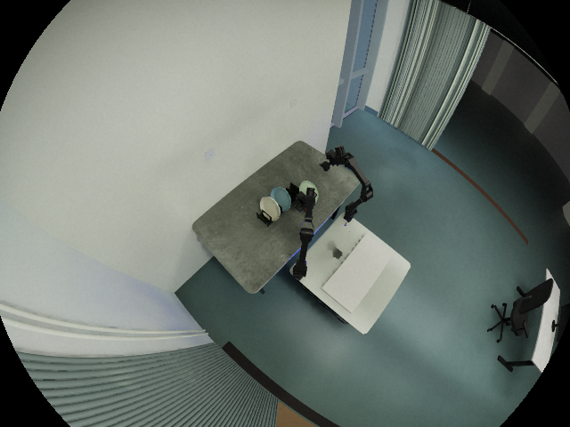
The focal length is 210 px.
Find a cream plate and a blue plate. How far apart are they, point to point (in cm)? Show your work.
Cream plate: at (265, 203), depth ≈ 158.3 cm
Blue plate: at (279, 191), depth ≈ 160.0 cm
Gap across the image ≈ 13.5 cm
Depth gap = 160.0 - 158.3 = 1.7 cm
Distance = √(gap across the image² + depth gap²) = √(13.5² + 1.7²) = 13.6 cm
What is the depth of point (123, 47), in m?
0.465
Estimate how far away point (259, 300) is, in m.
2.009
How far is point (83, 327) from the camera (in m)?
0.465
